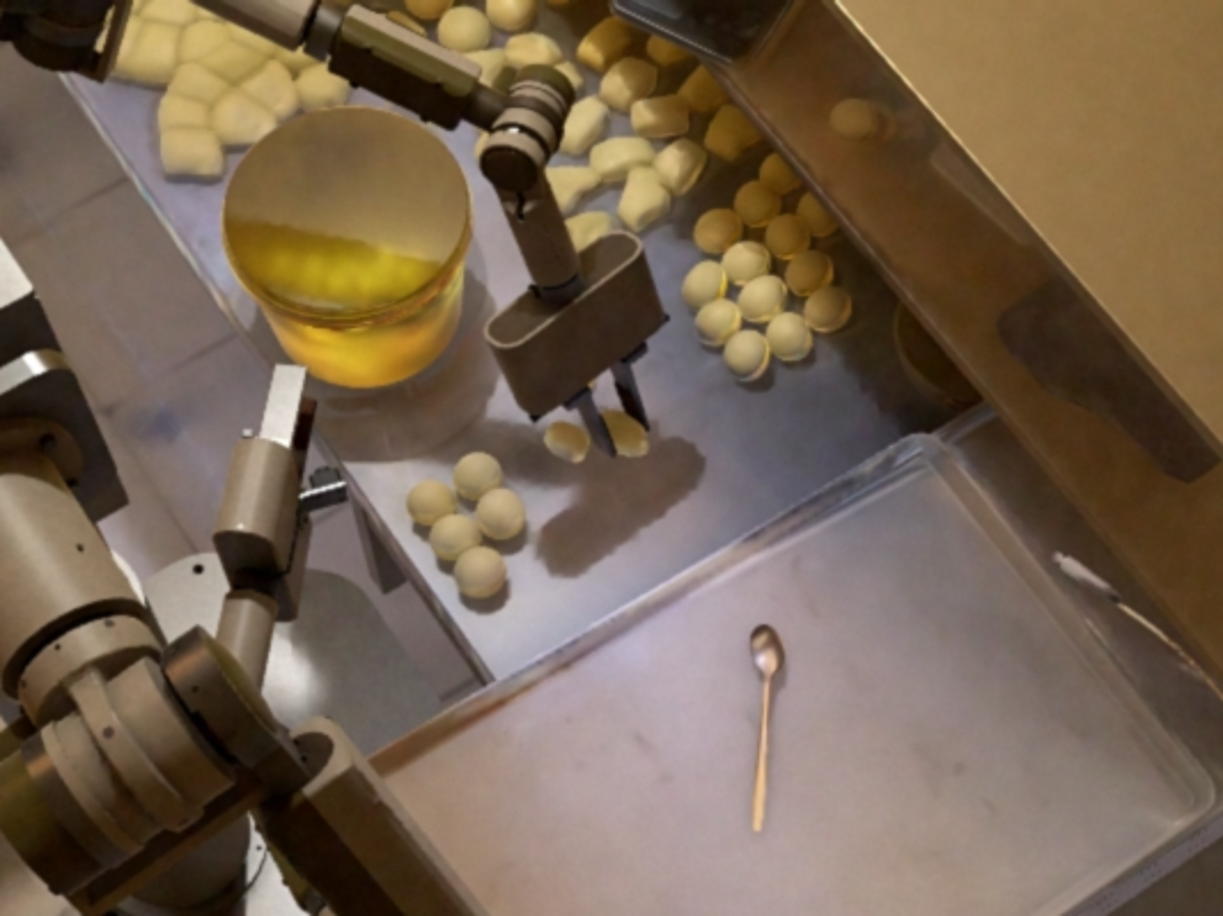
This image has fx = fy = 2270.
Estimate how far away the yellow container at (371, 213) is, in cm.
196.2
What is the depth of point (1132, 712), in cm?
184.5
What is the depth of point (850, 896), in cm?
177.6
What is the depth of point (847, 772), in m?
1.818
